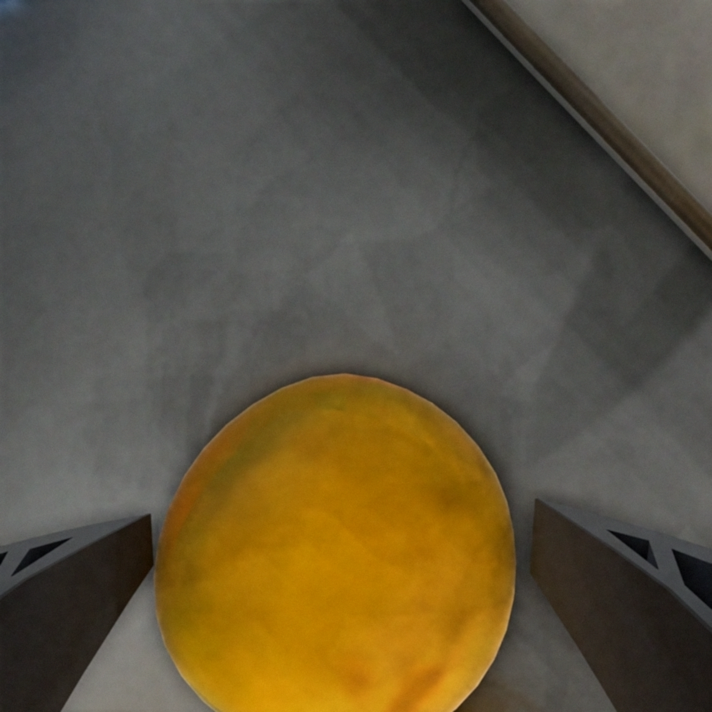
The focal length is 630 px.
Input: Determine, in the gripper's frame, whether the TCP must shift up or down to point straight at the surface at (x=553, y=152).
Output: up
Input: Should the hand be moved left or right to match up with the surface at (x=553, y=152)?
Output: right
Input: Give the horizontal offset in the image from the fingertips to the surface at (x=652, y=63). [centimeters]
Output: right 7.0 cm
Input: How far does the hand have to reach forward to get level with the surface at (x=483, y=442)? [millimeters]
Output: 21 mm
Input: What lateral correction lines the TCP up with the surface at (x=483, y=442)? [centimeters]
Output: right 3.2 cm
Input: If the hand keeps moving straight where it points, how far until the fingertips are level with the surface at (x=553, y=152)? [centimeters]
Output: 3.4 cm
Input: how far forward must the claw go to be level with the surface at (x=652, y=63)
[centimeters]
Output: 3.6 cm
